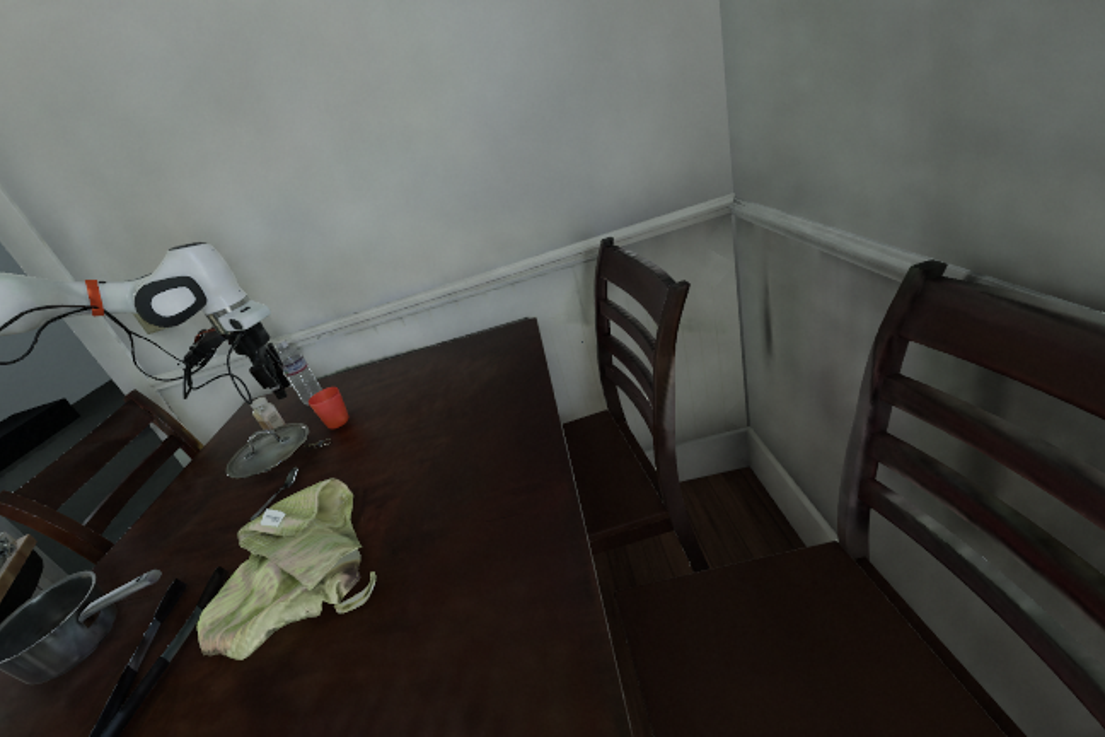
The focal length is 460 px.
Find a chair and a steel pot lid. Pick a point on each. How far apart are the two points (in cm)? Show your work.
Chair: at (652, 493), depth ≈ 102.6 cm
Steel pot lid: at (256, 452), depth ≈ 105.0 cm
Gap across the image ≈ 90.9 cm
Depth gap = 105.0 - 102.6 = 2.4 cm
Total distance = √(gap across the image² + depth gap²) = √(90.9² + 2.4²) = 90.9 cm
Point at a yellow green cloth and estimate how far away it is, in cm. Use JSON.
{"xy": [287, 543], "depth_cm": 71.9}
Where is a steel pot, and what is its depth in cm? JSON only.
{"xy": [34, 650], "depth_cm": 65.9}
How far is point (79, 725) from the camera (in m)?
0.611
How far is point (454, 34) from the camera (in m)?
1.045
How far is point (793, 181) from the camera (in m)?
0.911
